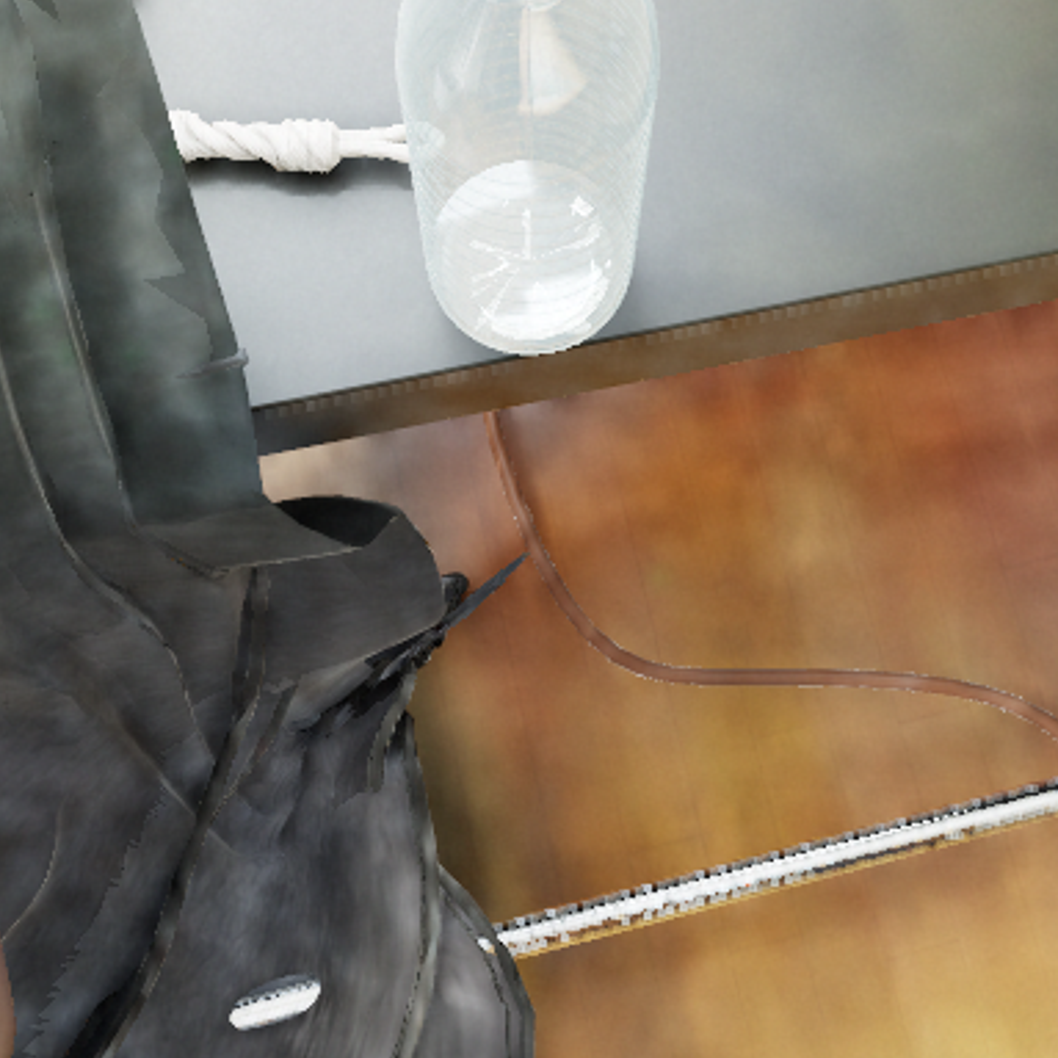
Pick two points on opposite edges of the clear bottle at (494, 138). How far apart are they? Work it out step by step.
Real size ≈ 5.8 cm
Edges: (406, 138), (651, 138)
Size in the image = 651 − 406 = 245 px
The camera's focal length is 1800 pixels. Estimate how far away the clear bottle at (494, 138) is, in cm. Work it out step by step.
Depth = focal length × real size ÷ size in the image = 1800 × 5.8 ÷ 245 = 42.6 cm
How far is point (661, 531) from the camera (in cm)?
98.4
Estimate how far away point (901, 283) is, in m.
0.545
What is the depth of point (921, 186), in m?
0.554
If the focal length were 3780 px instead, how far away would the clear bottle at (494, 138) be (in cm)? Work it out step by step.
Depth = focal length × real size ÷ size in the image = 3780 × 5.8 ÷ 245 = 89.5 cm
